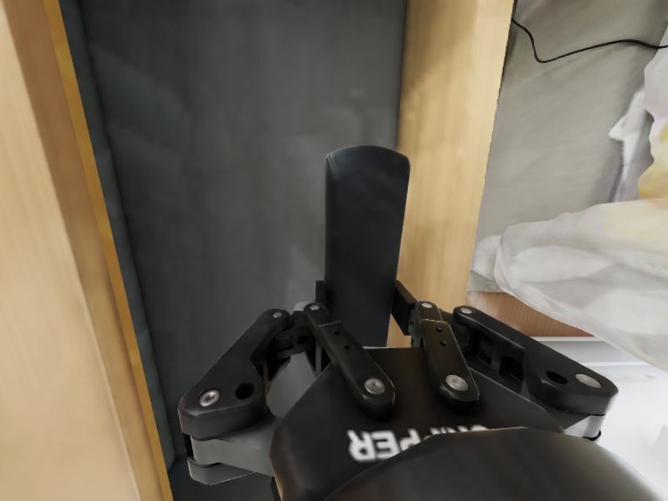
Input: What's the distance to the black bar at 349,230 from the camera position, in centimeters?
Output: 13.3
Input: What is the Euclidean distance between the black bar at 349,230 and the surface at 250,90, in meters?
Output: 0.283
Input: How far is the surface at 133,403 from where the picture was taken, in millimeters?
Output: 179
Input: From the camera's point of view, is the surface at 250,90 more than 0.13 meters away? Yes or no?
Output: yes
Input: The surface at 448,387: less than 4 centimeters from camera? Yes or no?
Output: no
